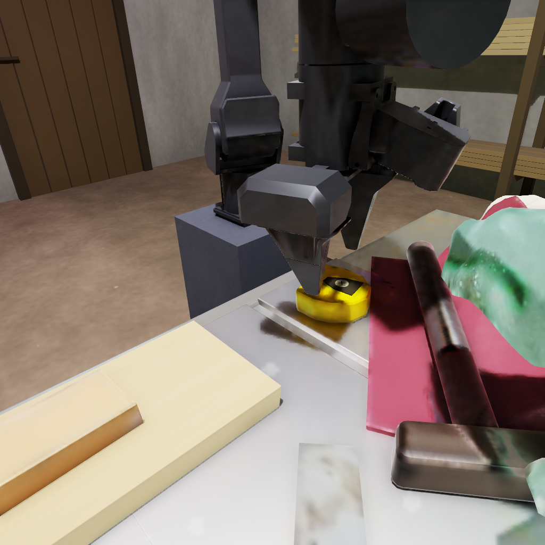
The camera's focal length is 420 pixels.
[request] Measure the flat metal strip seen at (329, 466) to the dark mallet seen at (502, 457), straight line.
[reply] 85 mm
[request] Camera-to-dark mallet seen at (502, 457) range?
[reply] 202 mm
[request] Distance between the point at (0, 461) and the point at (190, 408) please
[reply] 94 mm
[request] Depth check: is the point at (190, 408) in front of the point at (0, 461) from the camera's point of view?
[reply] no
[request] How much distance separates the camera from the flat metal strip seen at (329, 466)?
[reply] 227 mm
